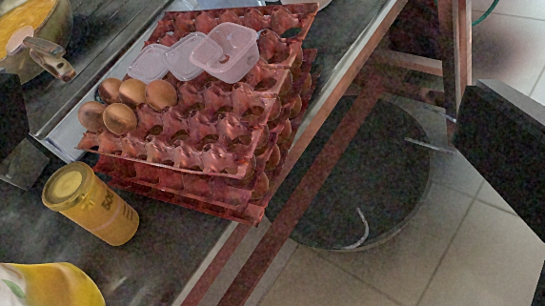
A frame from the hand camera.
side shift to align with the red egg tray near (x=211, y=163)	33 millimetres to the left
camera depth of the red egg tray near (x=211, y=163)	513 millimetres
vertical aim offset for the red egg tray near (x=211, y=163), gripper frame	234 millimetres down
